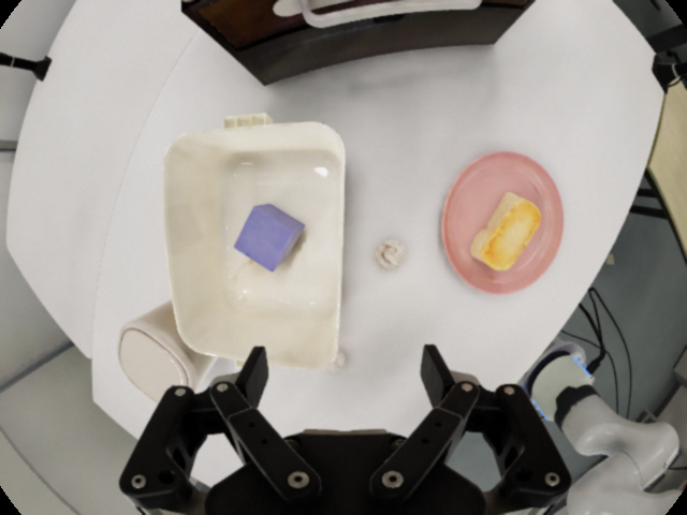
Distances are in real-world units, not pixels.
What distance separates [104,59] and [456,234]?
0.744 m

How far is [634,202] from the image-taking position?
38.34 inches

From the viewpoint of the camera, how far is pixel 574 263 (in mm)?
363

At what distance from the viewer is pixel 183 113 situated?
1.162 feet

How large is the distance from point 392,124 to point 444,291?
0.242m

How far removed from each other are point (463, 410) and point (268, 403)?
1.537ft

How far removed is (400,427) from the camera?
1.500 feet

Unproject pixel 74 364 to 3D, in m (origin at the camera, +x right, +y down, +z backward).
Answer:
(-1.358, 0.539, -0.903)

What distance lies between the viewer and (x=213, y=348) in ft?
0.984

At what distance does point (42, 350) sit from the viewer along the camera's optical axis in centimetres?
76.8

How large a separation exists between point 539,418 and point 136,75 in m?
0.645

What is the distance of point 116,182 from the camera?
1.274 ft

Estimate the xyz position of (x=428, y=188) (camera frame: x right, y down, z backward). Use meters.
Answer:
(0.113, -0.092, -0.359)

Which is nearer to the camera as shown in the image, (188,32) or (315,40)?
(315,40)

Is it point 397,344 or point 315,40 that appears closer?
point 315,40

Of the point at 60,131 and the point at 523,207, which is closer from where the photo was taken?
the point at 523,207

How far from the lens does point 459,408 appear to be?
0.090 m
